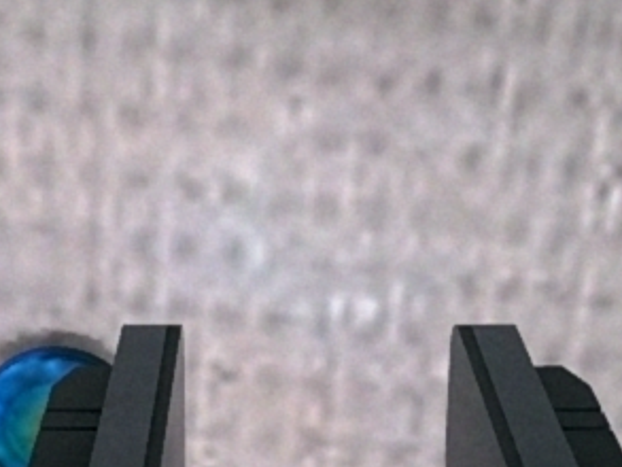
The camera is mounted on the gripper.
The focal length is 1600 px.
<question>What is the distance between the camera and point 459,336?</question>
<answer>177 mm</answer>
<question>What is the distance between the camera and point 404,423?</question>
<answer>285 mm</answer>
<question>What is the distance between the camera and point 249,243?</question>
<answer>271 mm</answer>
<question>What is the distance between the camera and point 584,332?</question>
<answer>278 mm</answer>
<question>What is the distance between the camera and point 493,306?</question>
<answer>276 mm</answer>
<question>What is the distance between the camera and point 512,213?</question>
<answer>269 mm</answer>
